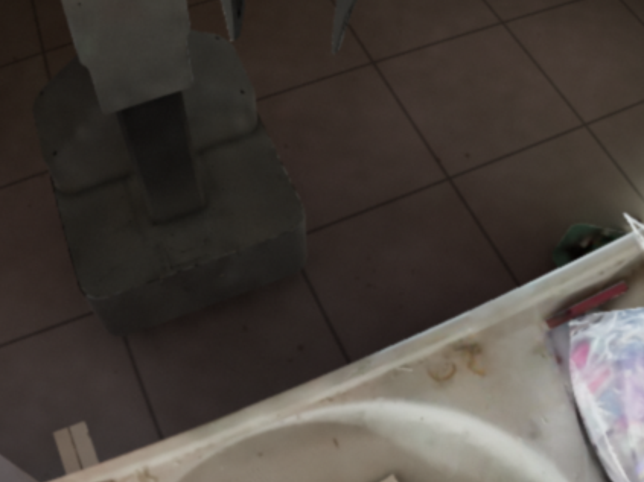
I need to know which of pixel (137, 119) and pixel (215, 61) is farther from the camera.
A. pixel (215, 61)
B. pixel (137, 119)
A.
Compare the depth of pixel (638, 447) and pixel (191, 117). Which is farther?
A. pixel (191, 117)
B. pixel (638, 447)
A.
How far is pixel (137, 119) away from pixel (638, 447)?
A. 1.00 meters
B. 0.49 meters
A.
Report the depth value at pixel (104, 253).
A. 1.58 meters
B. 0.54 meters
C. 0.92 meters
A.
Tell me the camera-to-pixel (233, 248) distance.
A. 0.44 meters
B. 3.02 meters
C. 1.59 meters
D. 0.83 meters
C.
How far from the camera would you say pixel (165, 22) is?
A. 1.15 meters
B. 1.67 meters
A.
